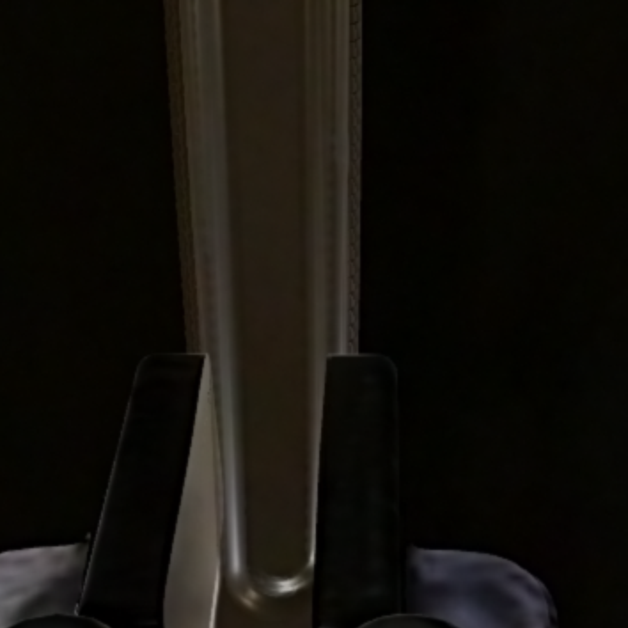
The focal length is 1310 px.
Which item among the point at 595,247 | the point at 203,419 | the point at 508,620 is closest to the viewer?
the point at 508,620

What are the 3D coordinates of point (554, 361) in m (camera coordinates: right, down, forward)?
(0.029, 0.006, 0.160)

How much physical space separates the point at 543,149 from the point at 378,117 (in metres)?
0.021

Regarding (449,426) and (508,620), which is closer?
(508,620)

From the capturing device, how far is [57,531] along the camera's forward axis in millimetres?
190

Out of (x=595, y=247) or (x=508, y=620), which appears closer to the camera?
(x=508, y=620)

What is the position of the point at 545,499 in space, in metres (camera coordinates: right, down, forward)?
(0.029, 0.023, 0.163)

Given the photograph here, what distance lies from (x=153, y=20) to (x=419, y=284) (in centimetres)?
4.9

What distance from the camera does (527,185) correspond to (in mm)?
158

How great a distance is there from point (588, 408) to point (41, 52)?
0.086m

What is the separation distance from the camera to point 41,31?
0.584ft

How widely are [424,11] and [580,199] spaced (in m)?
0.029

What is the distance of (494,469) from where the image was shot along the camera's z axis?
0.541 feet

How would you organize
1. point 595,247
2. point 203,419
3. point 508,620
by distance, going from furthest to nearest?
point 595,247 > point 203,419 > point 508,620

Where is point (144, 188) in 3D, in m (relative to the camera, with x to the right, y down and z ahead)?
(-0.022, -0.017, 0.176)

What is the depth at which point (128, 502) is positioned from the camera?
4.32 inches

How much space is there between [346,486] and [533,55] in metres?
0.067

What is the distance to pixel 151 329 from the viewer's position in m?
0.179

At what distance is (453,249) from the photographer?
162 millimetres

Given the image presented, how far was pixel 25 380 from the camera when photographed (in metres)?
0.188

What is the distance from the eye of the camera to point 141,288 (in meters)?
0.179

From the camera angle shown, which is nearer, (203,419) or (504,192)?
(203,419)
